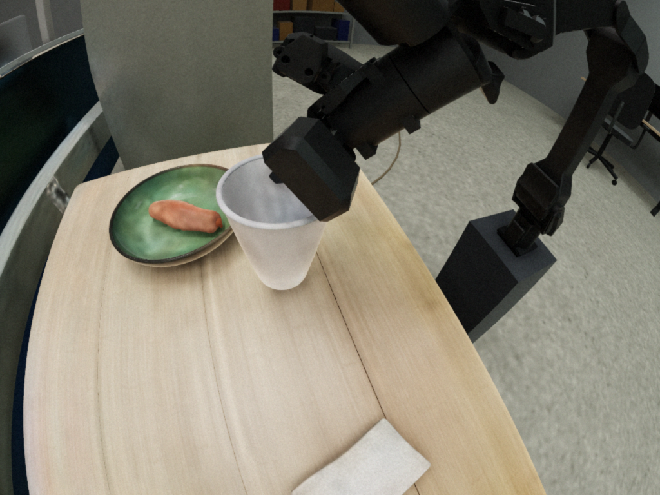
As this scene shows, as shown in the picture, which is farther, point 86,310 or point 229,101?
point 229,101

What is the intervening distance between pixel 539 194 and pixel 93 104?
1695 millimetres

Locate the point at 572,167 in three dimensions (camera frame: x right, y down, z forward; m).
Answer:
(0.342, -0.112, 0.302)

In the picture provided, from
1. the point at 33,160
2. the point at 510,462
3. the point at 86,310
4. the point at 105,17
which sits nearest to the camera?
the point at 510,462

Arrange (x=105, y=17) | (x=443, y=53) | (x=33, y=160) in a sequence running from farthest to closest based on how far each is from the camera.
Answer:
(x=33, y=160)
(x=105, y=17)
(x=443, y=53)

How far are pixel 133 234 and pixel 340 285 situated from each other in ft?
1.02

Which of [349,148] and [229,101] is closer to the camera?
[349,148]

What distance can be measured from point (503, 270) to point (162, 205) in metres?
0.53

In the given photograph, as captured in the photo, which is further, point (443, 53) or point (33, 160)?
point (33, 160)

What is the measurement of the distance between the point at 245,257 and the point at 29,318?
2.701 feet

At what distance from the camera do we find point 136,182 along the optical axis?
0.47 m

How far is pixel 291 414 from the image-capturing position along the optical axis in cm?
25.7

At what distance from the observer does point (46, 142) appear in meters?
0.65

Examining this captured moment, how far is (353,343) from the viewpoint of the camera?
314mm

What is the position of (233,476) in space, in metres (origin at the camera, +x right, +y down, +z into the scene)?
(-0.091, 0.217, 0.207)

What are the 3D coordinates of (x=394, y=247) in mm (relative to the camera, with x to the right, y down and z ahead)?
(92, 0, 415)

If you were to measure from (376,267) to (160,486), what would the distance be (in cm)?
36.9

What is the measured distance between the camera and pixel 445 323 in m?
0.34

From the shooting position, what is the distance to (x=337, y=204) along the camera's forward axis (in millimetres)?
172

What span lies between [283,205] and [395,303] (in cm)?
17.9

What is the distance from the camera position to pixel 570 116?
27.3 cm

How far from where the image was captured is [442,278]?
0.58 meters

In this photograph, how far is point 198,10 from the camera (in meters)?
0.54
